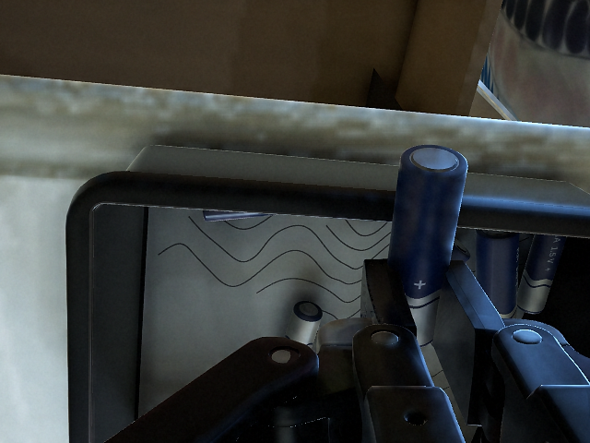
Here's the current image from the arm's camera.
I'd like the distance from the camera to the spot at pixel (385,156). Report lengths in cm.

22.9

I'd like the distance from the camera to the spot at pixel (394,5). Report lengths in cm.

38.1

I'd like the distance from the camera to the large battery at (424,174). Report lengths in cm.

14.1

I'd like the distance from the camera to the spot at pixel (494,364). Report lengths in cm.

12.7

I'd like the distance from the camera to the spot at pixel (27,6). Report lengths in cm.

35.6

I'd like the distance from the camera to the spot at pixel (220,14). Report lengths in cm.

37.1

